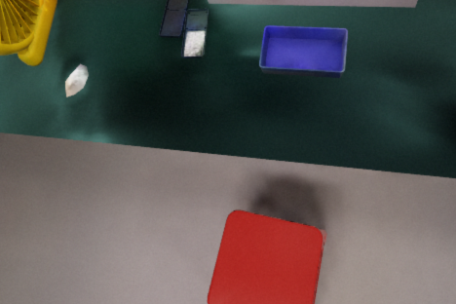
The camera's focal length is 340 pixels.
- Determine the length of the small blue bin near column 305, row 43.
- 6.7 inches
